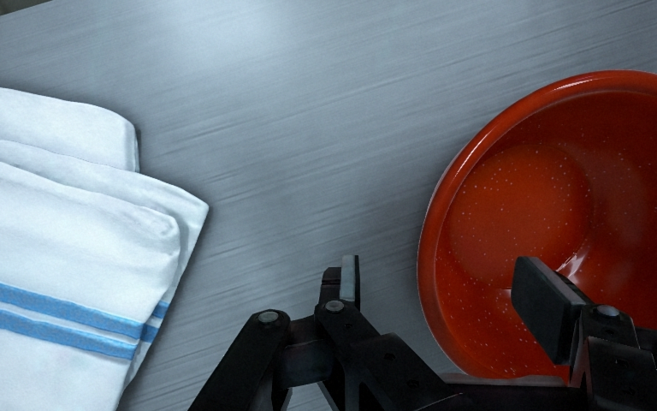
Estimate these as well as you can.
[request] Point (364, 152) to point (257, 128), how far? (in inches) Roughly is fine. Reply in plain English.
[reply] The segment joining point (364, 152) and point (257, 128) has a length of 2 inches.
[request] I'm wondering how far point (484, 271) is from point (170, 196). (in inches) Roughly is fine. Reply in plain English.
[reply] The estimated distance from point (484, 271) to point (170, 196) is 7 inches.
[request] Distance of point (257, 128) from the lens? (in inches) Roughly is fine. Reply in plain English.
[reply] From where the picture was taken, point (257, 128) is about 8 inches away.
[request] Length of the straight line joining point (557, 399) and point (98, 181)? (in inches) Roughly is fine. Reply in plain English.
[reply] The estimated distance from point (98, 181) to point (557, 399) is 8 inches.
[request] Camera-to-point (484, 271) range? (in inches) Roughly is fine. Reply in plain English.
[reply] Seen from the camera, point (484, 271) lies at a depth of 10 inches.
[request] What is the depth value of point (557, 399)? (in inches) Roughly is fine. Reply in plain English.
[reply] The distance between the lens and point (557, 399) is 3 inches.
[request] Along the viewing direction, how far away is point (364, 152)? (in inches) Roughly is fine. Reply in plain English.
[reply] As far as I can tell, point (364, 152) is 9 inches from the camera.
